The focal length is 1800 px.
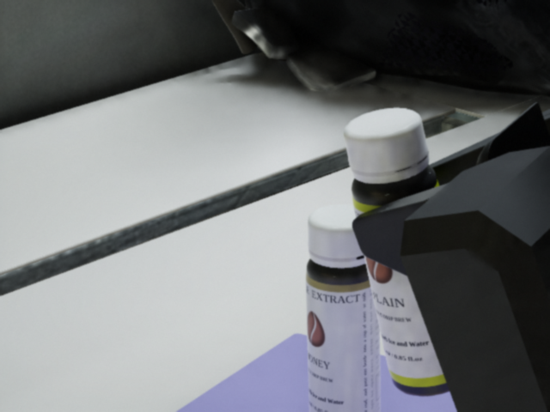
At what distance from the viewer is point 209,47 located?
1.022 meters

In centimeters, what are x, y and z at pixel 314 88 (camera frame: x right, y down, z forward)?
(2.1, -6.3, 96.1)

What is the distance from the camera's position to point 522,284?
35.7 centimetres

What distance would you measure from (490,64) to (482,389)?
0.571 metres

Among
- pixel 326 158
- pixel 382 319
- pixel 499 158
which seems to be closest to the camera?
pixel 499 158

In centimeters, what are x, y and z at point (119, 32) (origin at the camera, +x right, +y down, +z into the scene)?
(-8.4, -9.4, 97.3)

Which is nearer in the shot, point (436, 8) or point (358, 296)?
point (358, 296)

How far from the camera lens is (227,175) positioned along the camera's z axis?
845 millimetres

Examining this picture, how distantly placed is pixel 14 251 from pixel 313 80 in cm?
25.3

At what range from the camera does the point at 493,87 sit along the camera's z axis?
3.098ft

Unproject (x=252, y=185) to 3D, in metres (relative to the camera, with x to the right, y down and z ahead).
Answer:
(-0.011, -0.009, 0.837)

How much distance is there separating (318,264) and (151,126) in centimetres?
35.4

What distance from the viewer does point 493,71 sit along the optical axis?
3.055 ft

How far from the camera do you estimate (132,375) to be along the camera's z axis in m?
0.654

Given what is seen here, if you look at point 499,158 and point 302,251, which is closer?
point 499,158

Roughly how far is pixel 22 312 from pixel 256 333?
9.6cm

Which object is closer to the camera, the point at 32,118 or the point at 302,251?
the point at 302,251

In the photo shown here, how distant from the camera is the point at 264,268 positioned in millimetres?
742

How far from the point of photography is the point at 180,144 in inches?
34.95

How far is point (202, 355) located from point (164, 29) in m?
0.363

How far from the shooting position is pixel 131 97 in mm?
961

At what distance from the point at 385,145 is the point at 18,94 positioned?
1.630ft

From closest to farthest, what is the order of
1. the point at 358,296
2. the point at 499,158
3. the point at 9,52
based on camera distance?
the point at 499,158, the point at 358,296, the point at 9,52
